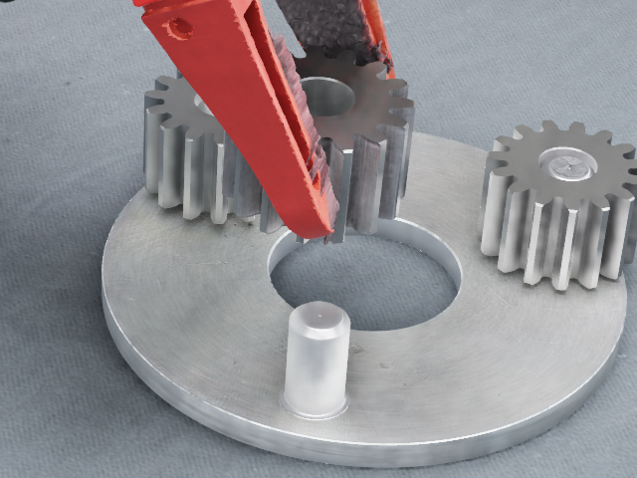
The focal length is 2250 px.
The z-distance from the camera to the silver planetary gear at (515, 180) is 23 inches.
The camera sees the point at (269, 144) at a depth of 19 inches.
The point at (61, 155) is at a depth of 25 inches.
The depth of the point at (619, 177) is 23 inches.
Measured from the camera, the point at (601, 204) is 23 inches away.
